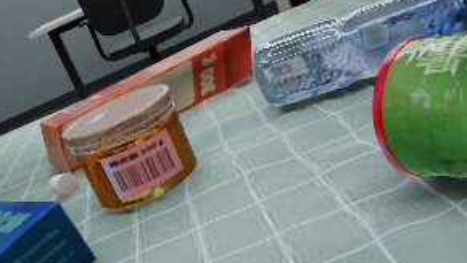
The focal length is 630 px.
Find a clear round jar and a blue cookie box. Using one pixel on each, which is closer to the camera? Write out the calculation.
Clear round jar: at (123, 186), depth ≈ 42.7 cm
Blue cookie box: at (13, 258), depth ≈ 34.2 cm
Depths: 34.2 < 42.7
Closer: blue cookie box
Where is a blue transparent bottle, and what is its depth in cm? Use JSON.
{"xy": [297, 79], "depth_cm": 47.6}
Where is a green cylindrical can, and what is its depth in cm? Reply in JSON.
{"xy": [425, 110], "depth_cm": 26.5}
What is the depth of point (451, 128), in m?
0.259
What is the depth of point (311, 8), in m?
0.870
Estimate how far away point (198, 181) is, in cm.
42.7
